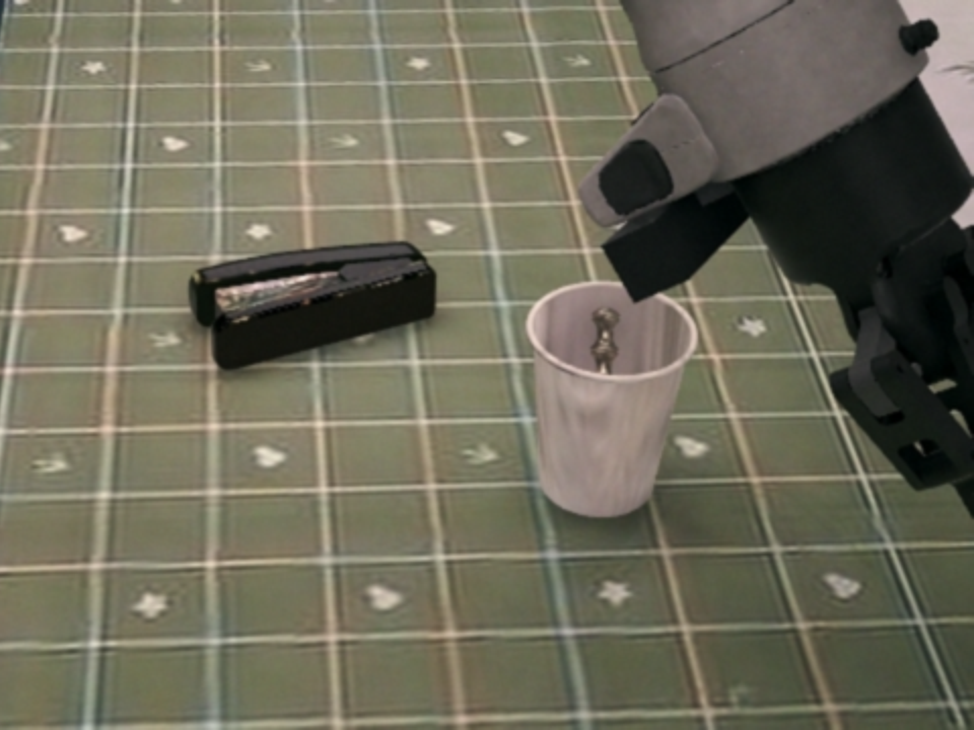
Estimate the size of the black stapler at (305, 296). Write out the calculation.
True size ≈ 11.9 cm
Edges: (199, 323), (429, 266)
Size in pixels = √((429 − 199)² + (323 − 266)²) = 237 px
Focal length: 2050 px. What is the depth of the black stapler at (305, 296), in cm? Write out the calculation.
Depth = focal length × true size ÷ size in pixels = 2050 × 11.9 ÷ 237 = 102.9 cm
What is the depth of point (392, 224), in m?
1.111
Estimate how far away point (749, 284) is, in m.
1.065
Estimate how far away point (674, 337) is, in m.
0.901
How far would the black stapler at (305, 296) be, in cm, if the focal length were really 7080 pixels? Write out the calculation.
Depth = focal length × true size ÷ size in pixels = 7080 × 11.9 ÷ 237 = 355.5 cm
